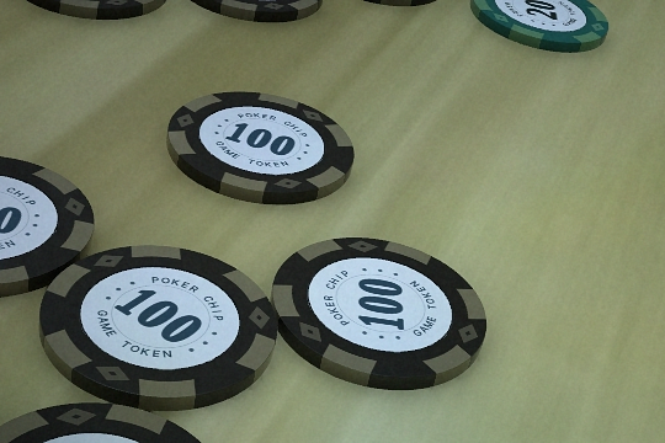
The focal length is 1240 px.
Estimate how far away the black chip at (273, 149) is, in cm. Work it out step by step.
Real span ≈ 4.0 cm
Edges: (167, 132), (353, 163)
Span in the image = √((353 − 167)² + (163 − 132)²) = 189 px
Depth = focal length × real span ÷ span in the image = 1240 × 4.0 ÷ 189 = 26.2 cm
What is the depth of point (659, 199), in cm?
28.6
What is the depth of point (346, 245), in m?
0.240
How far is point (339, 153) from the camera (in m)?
0.268
